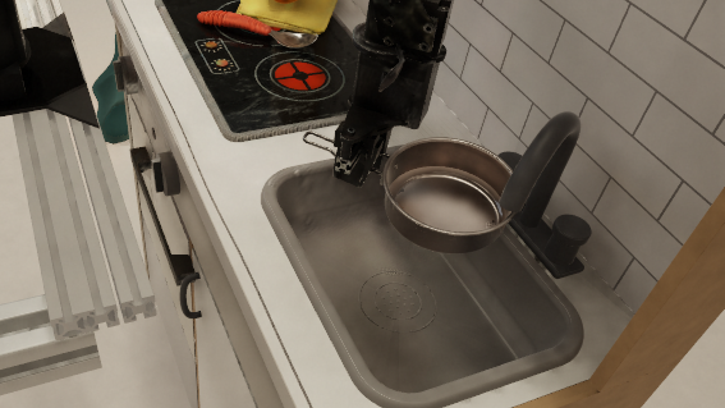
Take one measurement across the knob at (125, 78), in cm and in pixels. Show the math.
Actual size ≈ 4.1 cm
Endpoints: (122, 56), (128, 94)
Apparent size = sqrt((128 - 122)^2 + (94 - 56)^2) = 38 px
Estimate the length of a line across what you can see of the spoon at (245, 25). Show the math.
Actual size ≈ 12.7 cm
Endpoints: (199, 13), (311, 43)
Apparent size = sqrt((311 - 199)^2 + (43 - 13)^2) = 116 px
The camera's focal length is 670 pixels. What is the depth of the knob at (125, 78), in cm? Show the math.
Distance = focal length * actual size / apparent size = 670 * 4.1 / 38 = 72.3 cm
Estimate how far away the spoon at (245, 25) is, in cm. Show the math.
Distance = focal length * actual size / apparent size = 670 * 12.7 / 116 = 73.4 cm
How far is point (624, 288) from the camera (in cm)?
50.7
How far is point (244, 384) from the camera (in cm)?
56.4
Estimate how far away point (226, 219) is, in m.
0.531
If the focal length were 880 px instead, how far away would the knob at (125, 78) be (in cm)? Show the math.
Distance = focal length * actual size / apparent size = 880 * 4.1 / 38 = 94.9 cm
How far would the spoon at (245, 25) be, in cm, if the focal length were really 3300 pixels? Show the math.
Distance = focal length * actual size / apparent size = 3300 * 12.7 / 116 = 361.3 cm
